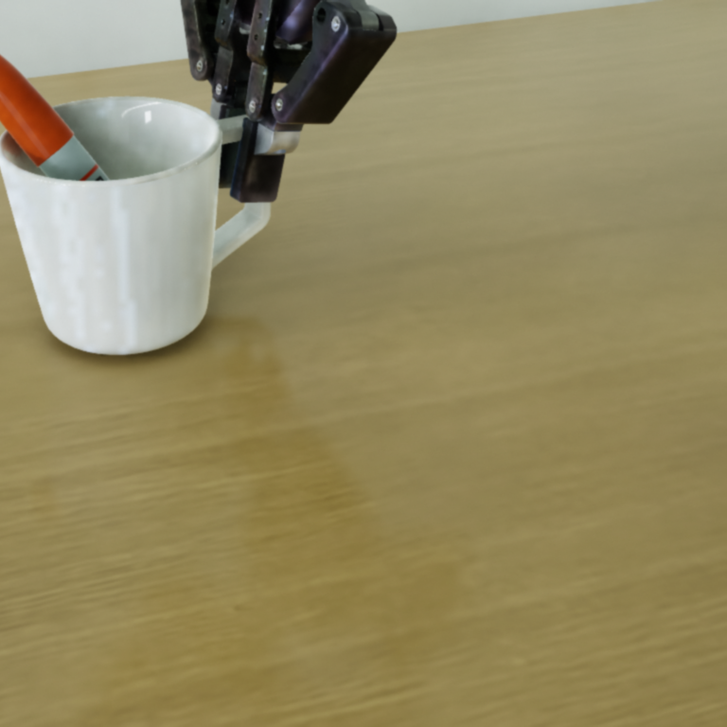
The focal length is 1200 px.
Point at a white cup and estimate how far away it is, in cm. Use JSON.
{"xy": [87, 265], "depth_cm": 49.5}
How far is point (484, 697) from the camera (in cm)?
36.5
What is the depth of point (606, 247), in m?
0.604
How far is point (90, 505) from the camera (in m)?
0.446
